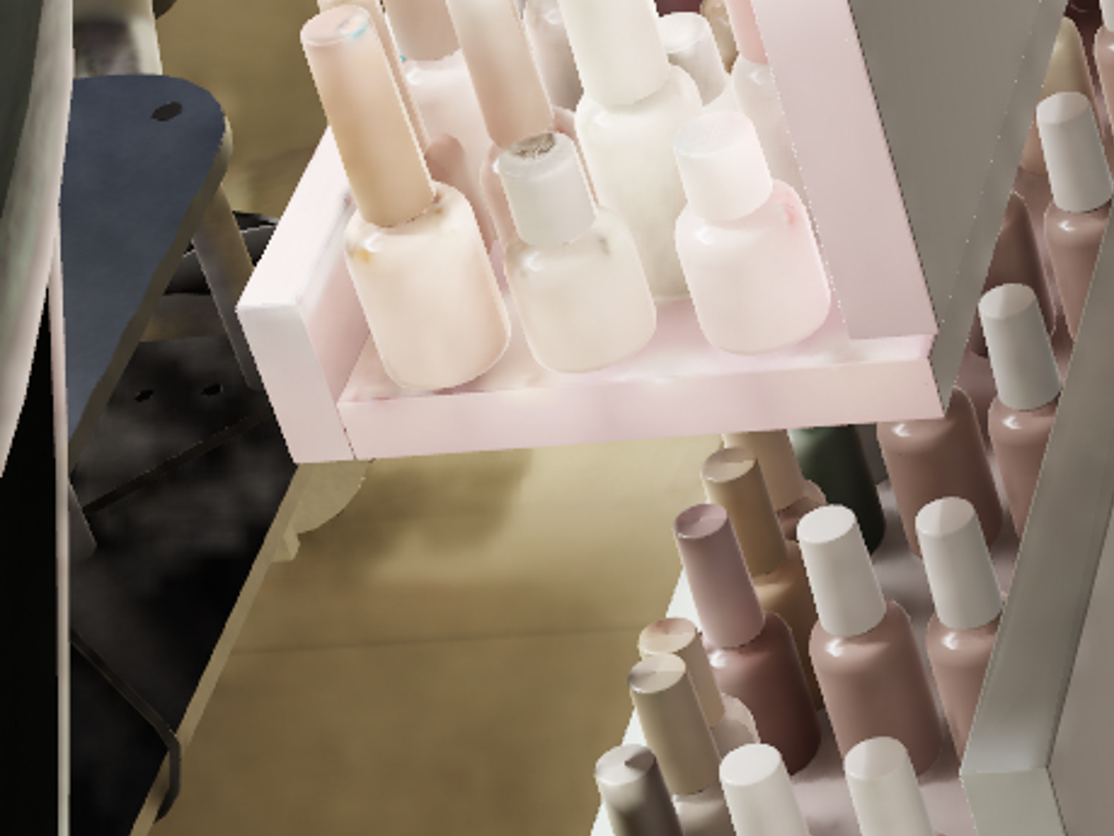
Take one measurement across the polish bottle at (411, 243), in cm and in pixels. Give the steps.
Physical span ≈ 8.2 cm
Edge pixels: (331, 9), (460, 385)
Span in the image = √((460 − 331)² + (385 − 9)²) = 398 px
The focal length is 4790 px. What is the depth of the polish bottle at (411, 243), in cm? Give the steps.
Depth = focal length × physical span ÷ span in the image = 4790 × 8.2 ÷ 398 = 98.7 cm
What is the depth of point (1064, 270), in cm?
126.0
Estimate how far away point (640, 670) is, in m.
1.096
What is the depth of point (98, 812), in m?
1.798
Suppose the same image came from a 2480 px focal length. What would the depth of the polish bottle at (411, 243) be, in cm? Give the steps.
Depth = focal length × physical span ÷ span in the image = 2480 × 8.2 ÷ 398 = 51.1 cm
